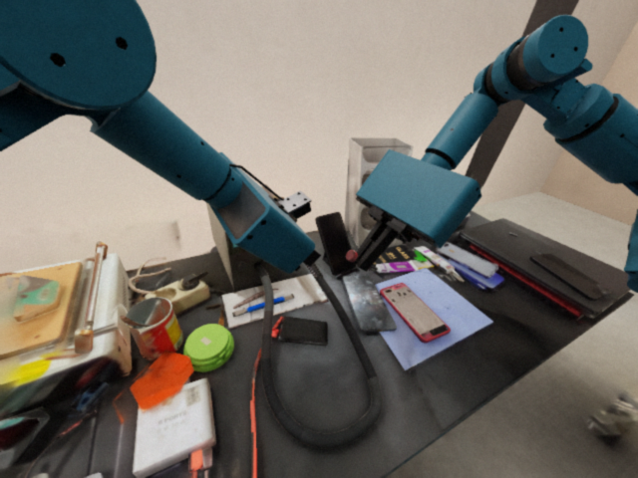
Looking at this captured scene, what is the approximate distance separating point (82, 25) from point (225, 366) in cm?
46.3

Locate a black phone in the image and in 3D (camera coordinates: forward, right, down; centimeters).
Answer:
(335, 249), at (65.7, 4.1, 2.6)

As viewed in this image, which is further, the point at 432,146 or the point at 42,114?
the point at 432,146

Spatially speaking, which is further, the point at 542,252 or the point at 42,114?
the point at 542,252

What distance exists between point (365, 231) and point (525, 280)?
1.348 ft

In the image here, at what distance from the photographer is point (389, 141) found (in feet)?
2.60

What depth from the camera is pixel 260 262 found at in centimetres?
58.1

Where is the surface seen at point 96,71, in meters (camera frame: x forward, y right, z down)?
(0.109, -0.092, -0.070)

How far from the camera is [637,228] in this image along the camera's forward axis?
33.4cm

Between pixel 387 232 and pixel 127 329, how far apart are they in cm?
48.2

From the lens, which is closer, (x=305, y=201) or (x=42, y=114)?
(x=42, y=114)

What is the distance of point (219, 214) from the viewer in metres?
0.26

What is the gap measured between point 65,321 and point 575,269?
3.486 ft

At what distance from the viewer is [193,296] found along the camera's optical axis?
21.25 inches

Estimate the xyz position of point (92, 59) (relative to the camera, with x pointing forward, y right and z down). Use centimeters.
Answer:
(10.7, -9.2, -7.3)

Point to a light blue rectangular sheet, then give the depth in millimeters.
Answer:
(468,317), 566 millimeters

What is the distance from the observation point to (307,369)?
17.81 inches

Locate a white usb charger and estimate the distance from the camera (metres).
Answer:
[159, 448], 0.327 metres

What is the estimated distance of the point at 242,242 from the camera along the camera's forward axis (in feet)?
0.74

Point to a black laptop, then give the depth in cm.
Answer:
[488,239], 75.9 cm

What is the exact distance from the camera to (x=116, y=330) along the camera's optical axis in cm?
41.6
